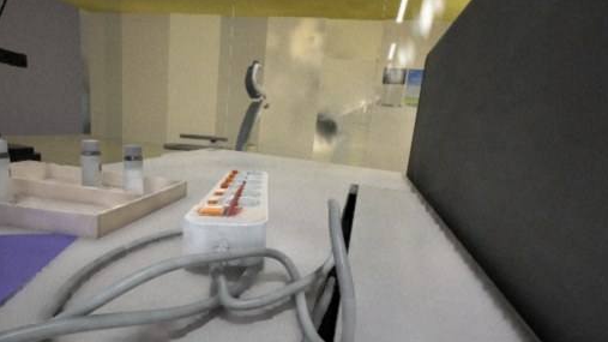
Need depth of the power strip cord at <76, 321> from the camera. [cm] 13.4 centimeters
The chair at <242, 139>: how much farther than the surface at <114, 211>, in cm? 159.6 centimeters
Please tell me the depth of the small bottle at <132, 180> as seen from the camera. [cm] 40.0 centimeters
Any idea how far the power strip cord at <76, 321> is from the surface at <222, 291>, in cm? 7.9 centimeters
